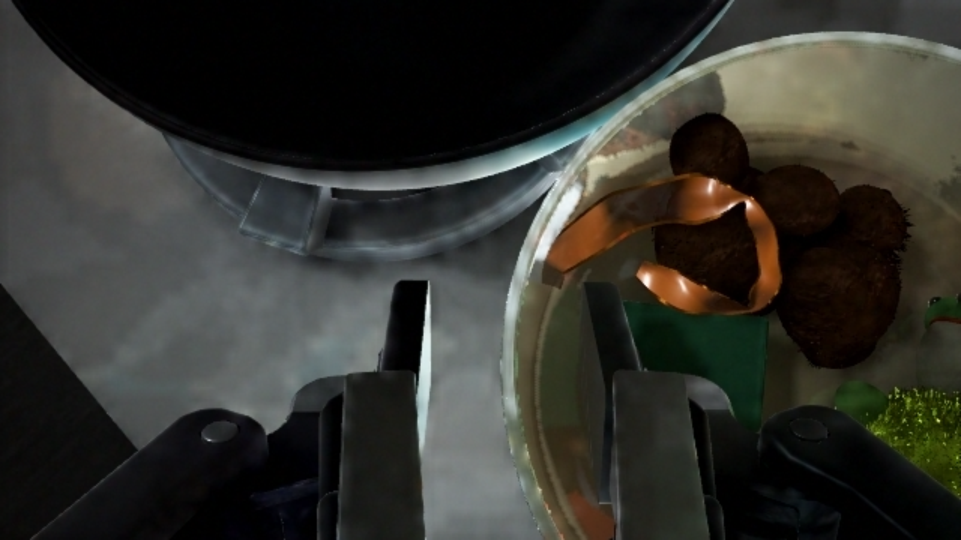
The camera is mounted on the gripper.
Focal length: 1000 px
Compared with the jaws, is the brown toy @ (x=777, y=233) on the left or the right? Confirmed: right.
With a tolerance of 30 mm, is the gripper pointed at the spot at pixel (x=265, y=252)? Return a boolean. False
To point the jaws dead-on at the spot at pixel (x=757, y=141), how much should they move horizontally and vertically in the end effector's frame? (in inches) Go 2.3 in right and 0.6 in up.
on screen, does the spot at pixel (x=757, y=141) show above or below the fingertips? The spot at pixel (x=757, y=141) appears above the fingertips in the image.
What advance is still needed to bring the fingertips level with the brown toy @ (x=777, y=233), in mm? 25 mm.
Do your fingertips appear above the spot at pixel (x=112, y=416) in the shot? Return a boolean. True.
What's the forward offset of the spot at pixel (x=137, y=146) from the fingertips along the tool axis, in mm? 108 mm from the fingertips.
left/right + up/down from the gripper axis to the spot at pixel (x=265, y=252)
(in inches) Shift 2.5 in left and 1.1 in down.
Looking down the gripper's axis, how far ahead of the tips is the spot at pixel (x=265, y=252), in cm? About 8.5 cm along the axis.
